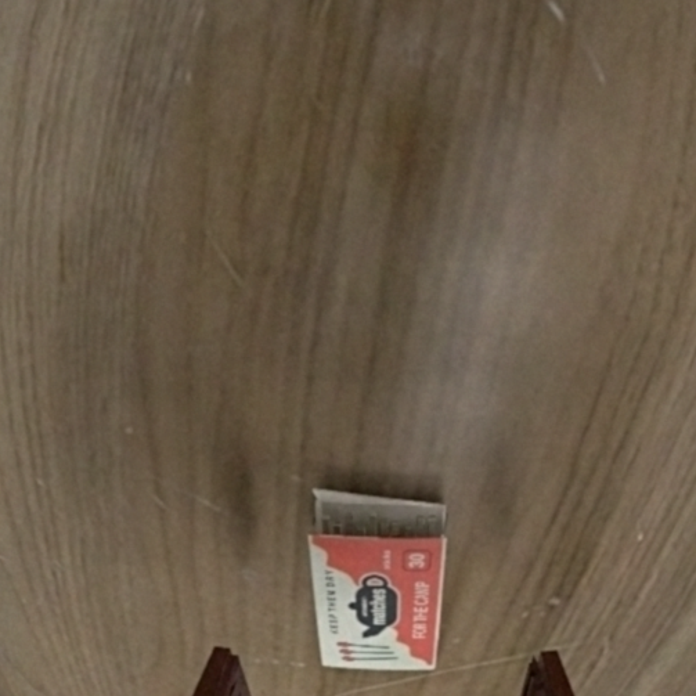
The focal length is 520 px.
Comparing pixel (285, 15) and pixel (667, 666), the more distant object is pixel (667, 666).
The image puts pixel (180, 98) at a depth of 11.1cm.
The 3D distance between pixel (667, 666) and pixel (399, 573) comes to 12.9cm.
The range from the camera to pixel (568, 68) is 10.0cm.
